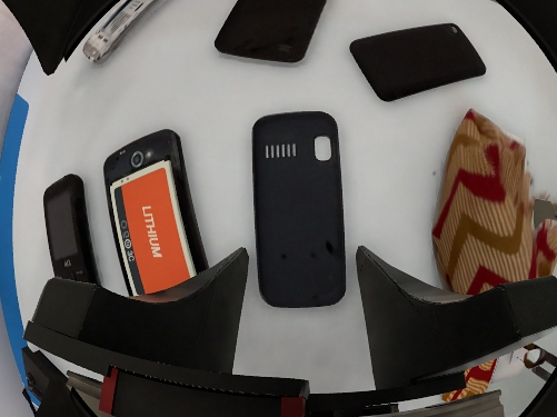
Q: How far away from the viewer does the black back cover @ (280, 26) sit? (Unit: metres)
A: The camera is 0.166 m from the black back cover @ (280, 26).
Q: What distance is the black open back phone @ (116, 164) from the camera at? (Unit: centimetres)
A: Maybe 16.6 cm.
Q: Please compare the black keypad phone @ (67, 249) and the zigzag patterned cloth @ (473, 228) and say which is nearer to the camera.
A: The zigzag patterned cloth is closer.
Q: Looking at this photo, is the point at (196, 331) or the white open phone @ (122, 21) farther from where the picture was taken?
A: The white open phone @ (122, 21), by depth.
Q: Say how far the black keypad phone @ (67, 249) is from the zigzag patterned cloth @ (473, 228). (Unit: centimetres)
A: It comes to 28.2 cm.
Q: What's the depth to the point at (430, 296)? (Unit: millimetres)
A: 66 mm or so.
